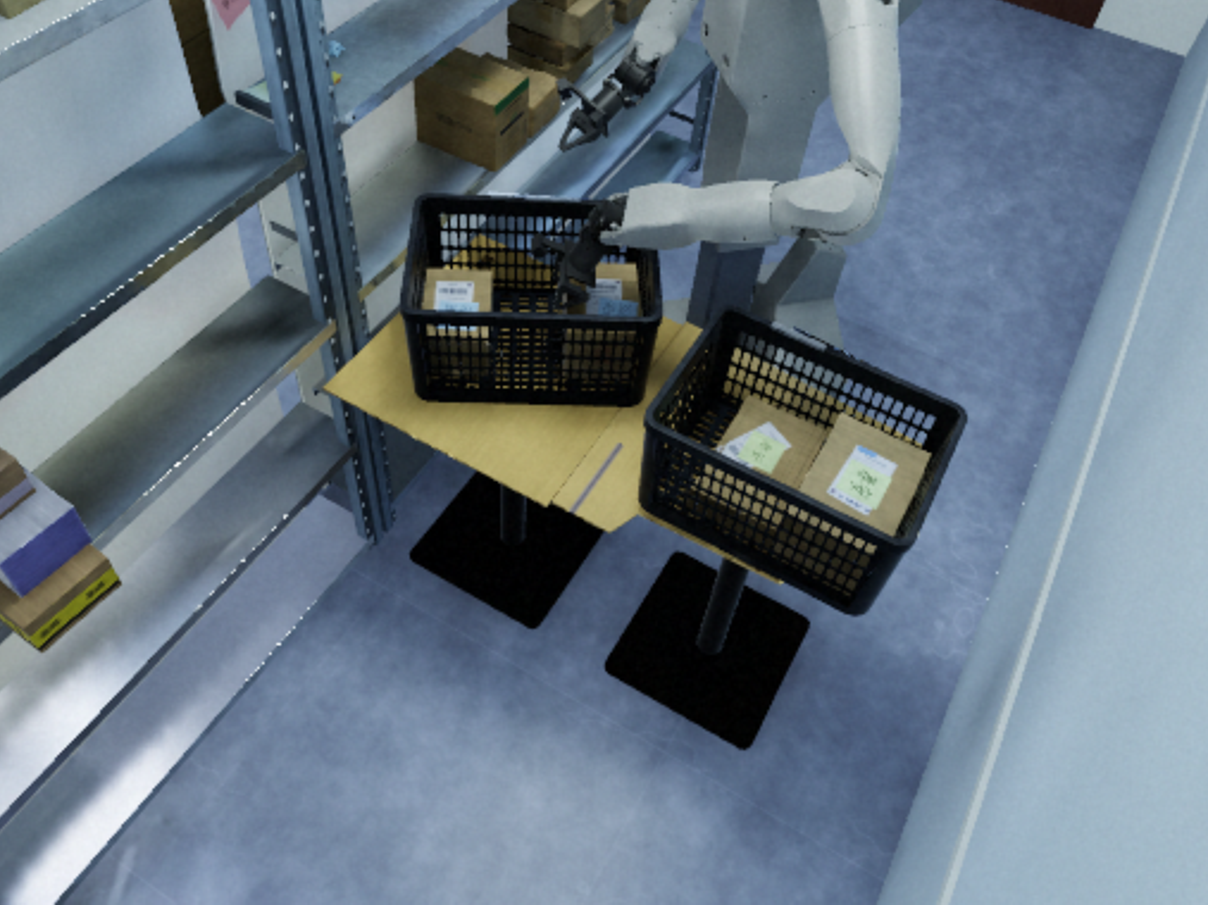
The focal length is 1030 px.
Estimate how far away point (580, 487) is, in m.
1.935
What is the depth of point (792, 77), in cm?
206.1
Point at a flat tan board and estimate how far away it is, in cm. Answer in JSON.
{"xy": [530, 448], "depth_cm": 198.6}
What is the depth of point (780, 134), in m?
2.167
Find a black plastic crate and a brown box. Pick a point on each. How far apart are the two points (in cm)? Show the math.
Black plastic crate: at (725, 320), depth ≈ 191.0 cm
Brown box: at (484, 120), depth ≈ 223.8 cm
Difference across the image ≈ 66.5 cm
Depth difference = 223.8 − 191.0 = 32.8 cm
Distance = √(difference across the image² + depth difference²) = √(66.5² + 32.8²) = 74.1 cm
